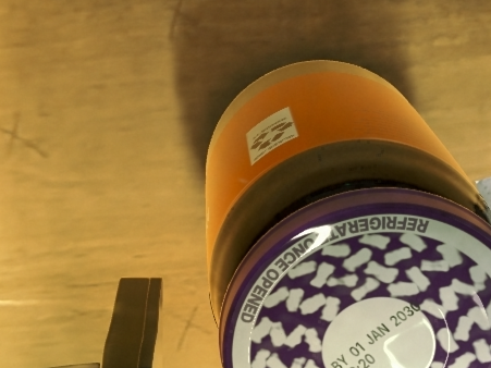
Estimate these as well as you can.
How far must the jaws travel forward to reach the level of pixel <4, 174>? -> 15.8cm.
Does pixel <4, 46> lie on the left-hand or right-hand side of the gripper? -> Left.
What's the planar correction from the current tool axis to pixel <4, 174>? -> Left: 9.8cm / down: 2.3cm.
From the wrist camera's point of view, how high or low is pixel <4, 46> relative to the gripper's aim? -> Up: 2.0cm.
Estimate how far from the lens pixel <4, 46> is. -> 31.6cm.
